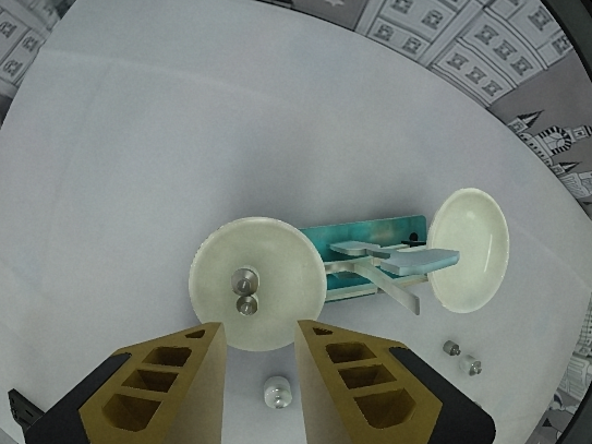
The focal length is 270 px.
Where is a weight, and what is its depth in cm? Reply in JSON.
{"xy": [243, 284], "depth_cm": 12.0}
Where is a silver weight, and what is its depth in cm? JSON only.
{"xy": [275, 397], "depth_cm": 19.2}
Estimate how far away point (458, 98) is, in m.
0.23
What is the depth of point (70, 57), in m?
0.21
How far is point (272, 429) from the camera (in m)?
0.21
